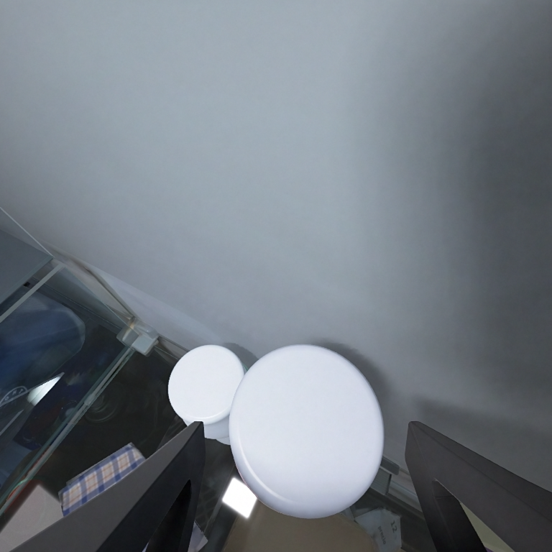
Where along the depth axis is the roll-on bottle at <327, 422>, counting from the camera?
approx. 82 mm

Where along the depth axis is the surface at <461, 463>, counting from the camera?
approx. 63 mm

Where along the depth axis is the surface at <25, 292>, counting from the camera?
approx. 312 mm

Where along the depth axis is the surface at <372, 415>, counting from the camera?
approx. 83 mm

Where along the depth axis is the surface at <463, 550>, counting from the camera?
approx. 65 mm

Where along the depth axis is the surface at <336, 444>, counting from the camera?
approx. 79 mm

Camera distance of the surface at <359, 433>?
approx. 81 mm

